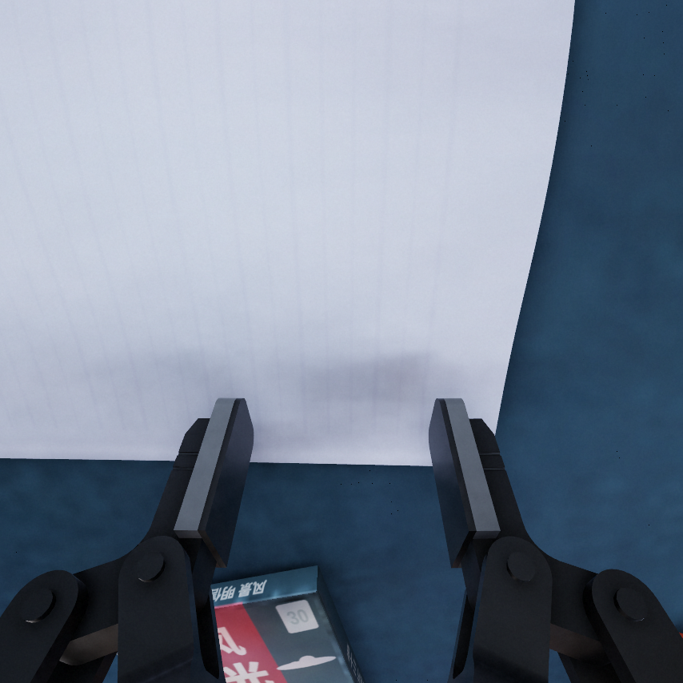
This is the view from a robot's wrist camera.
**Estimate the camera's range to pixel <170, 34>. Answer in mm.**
94

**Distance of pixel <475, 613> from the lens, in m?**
0.076

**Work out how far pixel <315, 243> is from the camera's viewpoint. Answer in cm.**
11.1

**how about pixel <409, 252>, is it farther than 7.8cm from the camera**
yes

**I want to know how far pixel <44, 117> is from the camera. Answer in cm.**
10.2

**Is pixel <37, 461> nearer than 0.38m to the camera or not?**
yes

